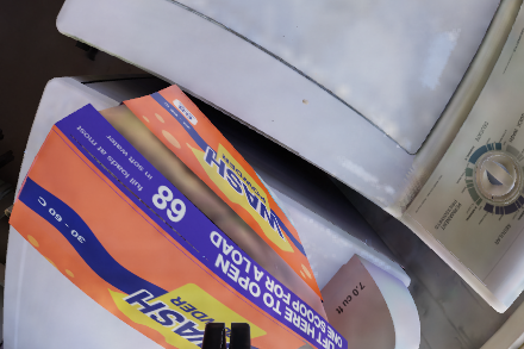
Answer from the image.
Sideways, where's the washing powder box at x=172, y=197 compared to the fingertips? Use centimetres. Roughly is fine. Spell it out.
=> Left: three centimetres
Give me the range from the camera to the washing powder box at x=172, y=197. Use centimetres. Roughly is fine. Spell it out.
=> Fourteen centimetres
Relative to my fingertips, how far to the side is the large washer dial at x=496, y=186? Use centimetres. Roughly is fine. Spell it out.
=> Right: thirty-two centimetres
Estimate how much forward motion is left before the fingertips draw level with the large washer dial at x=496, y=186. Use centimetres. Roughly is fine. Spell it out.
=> Nineteen centimetres
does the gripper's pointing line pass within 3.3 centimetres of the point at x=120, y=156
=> No
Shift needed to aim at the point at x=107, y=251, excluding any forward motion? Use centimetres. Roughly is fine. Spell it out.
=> Left: six centimetres; up: two centimetres
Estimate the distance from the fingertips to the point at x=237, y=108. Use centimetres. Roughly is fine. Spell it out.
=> Thirty centimetres
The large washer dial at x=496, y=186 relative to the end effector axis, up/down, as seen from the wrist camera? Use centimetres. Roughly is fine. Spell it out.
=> Up: two centimetres
